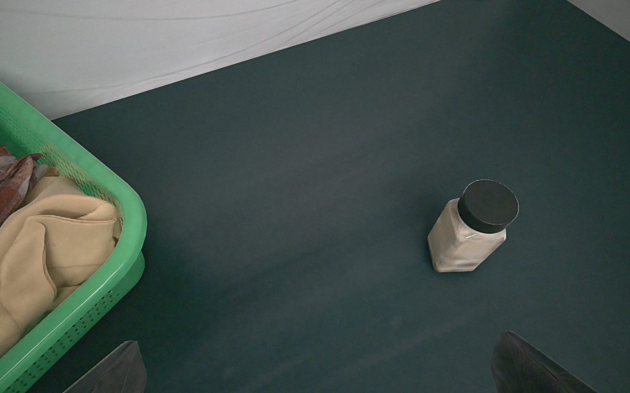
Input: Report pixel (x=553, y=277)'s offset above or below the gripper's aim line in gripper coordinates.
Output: down by 6 in
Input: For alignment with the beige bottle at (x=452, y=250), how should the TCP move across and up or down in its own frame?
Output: right by 5 in, then down by 4 in
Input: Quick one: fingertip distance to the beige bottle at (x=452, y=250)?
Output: 10 in
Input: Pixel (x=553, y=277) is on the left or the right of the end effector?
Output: right
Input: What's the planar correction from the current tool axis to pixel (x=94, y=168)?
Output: left by 8 in, then down by 2 in
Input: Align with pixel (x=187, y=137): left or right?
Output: left
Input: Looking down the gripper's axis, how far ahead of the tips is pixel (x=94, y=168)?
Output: 9 in
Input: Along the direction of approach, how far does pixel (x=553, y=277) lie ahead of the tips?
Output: 8 in
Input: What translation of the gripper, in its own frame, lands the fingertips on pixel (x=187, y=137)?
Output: left by 6 in, then down by 3 in, then forward by 15 in
